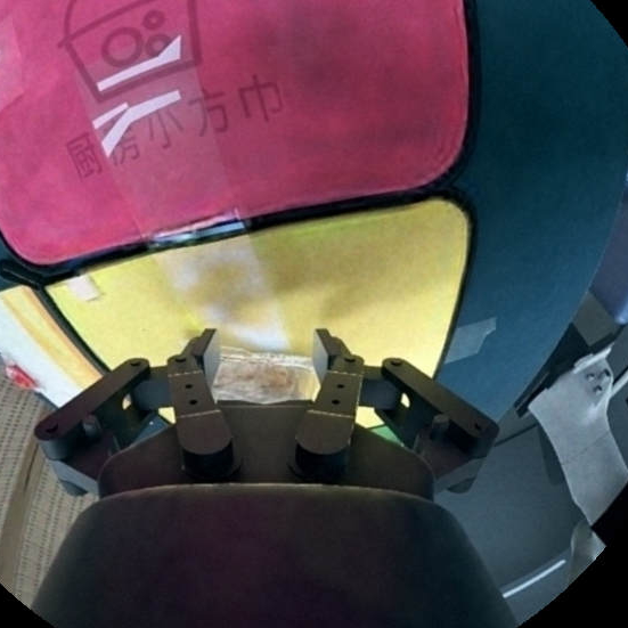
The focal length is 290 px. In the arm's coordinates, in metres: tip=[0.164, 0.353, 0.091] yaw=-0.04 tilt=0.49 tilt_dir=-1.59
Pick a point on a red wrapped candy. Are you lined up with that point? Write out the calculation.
Red wrapped candy: pixel (33, 385)
Going straight down, the gripper lands at: (265, 313)
Gap right in the image: about -0.269 m
Gap up in the image: about -0.119 m
Image right, in the arm's axes = (cos(yaw), sin(yaw)) = (cos(-0.04), sin(-0.04)) = (0.999, -0.040)
Image up, in the arm's axes = (-sin(yaw), cos(yaw)) = (0.040, 0.999)
Move = gap right * image right + gap up * image up = -0.269 * (0.999, -0.040) + (-0.119) * (0.040, 0.999) = (-0.273, -0.108) m
Target = tip + move = (0.164, 0.353) + (-0.273, -0.108) = (-0.109, 0.245) m
Distance to move = sqrt((-0.273)^2 + (-0.108)^2) = 0.294 m
Lined up (within 0.02 m)? 0.294 >= 0.02, so no
